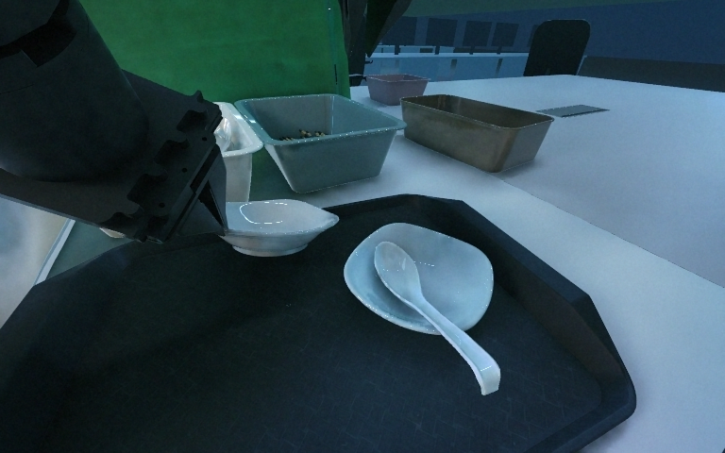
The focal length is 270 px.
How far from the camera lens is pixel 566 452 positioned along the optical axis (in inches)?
6.06

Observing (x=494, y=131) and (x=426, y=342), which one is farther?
(x=494, y=131)

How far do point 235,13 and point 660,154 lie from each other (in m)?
0.958

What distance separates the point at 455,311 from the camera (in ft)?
0.748

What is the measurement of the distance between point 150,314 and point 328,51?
592 millimetres

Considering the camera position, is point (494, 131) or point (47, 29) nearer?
point (47, 29)

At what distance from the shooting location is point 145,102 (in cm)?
12.9

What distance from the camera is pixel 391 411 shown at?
0.584ft

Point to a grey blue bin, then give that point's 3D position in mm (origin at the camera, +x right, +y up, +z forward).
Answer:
[342,159], at (-31, 104, 412)

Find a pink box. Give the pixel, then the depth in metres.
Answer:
[393,86], 0.929 metres

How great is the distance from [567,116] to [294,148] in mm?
987

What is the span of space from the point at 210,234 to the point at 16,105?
252mm

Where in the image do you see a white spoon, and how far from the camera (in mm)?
[407, 280], 257 mm

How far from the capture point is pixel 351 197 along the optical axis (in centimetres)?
42.0

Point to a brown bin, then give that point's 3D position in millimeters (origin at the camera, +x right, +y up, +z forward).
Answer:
(476, 137), at (213, 167, 499)

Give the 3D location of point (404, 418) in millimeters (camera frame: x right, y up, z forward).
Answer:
(28, -126, 175)

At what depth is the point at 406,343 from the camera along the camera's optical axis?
218 mm

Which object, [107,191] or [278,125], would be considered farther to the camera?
[278,125]

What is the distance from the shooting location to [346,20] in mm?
300

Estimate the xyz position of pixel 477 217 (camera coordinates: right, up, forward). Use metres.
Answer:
(0.138, 0.011, 0.320)

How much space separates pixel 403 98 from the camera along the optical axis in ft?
2.119
